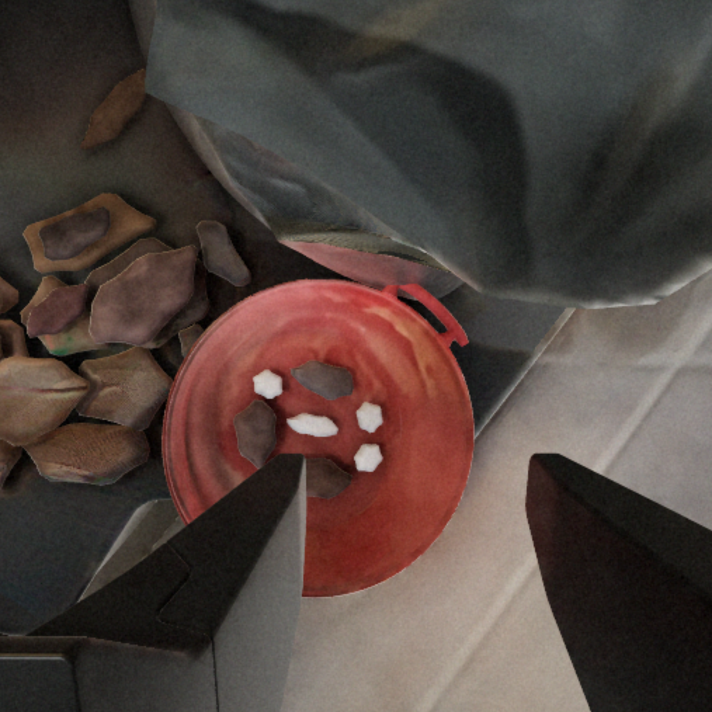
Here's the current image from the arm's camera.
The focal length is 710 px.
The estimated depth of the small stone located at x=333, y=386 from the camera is 34.9 centimetres.
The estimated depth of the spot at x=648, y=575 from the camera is 7.4 centimetres.
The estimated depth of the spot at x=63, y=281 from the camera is 32.9 centimetres.
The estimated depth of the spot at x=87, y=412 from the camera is 31.8 centimetres.
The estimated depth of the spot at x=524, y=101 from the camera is 16.4 centimetres.
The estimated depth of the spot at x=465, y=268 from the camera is 18.8 centimetres.
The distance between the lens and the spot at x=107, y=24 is 33.5 centimetres.
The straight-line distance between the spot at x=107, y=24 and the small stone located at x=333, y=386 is 20.5 centimetres.
